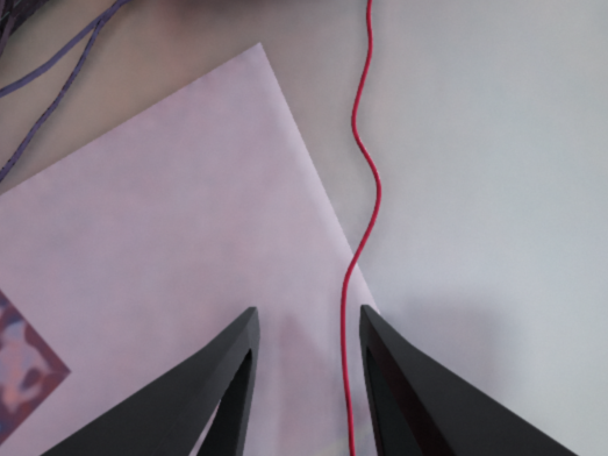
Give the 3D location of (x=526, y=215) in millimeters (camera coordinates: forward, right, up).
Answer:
(143, 109, 6)

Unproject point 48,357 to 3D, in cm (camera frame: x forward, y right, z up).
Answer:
(13.5, -11.1, -5.6)

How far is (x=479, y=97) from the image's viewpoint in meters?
0.149

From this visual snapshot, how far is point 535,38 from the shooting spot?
152 millimetres

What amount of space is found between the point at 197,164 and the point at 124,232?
1.76 inches

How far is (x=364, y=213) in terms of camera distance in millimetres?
143

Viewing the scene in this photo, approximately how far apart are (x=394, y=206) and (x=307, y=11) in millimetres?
109

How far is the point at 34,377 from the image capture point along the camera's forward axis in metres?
0.134

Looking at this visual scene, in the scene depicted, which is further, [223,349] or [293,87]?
[293,87]

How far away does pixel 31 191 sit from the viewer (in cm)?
14.1

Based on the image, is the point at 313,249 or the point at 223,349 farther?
the point at 313,249

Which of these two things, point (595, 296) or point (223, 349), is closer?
point (223, 349)

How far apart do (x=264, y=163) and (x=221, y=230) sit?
38mm

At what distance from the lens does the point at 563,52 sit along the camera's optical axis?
151mm

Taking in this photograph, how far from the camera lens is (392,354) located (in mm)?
72

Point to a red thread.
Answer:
(347,386)

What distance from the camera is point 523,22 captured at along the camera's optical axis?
0.500 ft

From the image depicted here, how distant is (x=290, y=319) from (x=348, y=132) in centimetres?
9.4
